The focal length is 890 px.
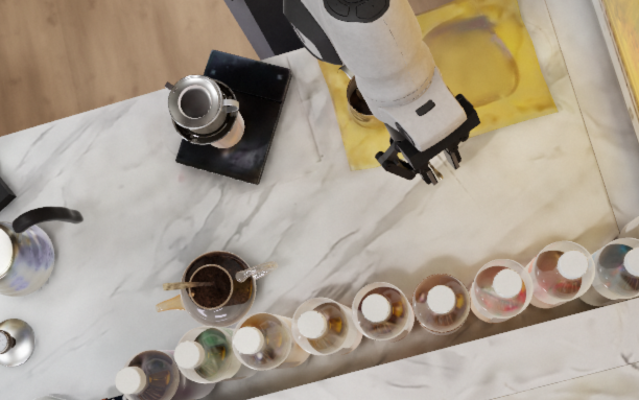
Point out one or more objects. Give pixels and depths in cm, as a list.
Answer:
- black scale (268, 81): 133.8 cm
- clear glass teapot (217, 307): 124.2 cm

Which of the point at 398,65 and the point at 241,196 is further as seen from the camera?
the point at 241,196

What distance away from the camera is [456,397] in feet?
3.398

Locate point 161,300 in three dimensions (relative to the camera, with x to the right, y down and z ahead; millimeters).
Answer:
(-235, 149, 1327)

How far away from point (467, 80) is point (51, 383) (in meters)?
0.762

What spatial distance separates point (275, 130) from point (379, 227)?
0.705 ft

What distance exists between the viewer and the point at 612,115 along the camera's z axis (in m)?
1.284

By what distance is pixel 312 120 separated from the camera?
1342mm

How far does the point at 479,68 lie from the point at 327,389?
543mm

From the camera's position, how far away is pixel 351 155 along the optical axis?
1.324 meters

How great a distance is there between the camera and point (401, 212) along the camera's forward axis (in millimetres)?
1301

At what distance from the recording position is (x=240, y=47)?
2.264 metres

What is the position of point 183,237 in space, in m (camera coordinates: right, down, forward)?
(-0.204, 0.056, 1.339)

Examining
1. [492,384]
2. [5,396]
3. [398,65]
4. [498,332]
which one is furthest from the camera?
[5,396]

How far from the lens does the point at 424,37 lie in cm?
133.9

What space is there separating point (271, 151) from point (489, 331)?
0.413 m

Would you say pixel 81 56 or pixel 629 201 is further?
pixel 81 56

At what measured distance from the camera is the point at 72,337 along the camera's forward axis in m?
1.335
